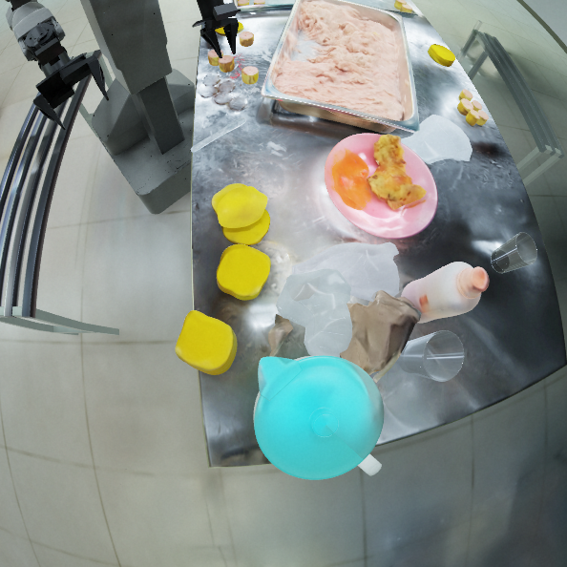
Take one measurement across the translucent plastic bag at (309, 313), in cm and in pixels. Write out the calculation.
Actual span ≈ 9.7 cm
Endpoints: (280, 314), (349, 312)
Span in pixels = √((349 - 280)² + (314 - 312)²) = 69 px
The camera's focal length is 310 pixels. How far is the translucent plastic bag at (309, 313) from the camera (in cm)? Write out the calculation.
Distance from the camera = focal length × actual span / span in pixels = 310 × 9.7 / 69 = 43.6 cm
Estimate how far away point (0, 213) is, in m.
0.755
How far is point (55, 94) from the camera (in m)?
0.435
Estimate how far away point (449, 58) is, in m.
0.709
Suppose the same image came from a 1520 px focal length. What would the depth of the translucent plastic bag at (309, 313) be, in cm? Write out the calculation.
Distance from the camera = focal length × actual span / span in pixels = 1520 × 9.7 / 69 = 213.7 cm
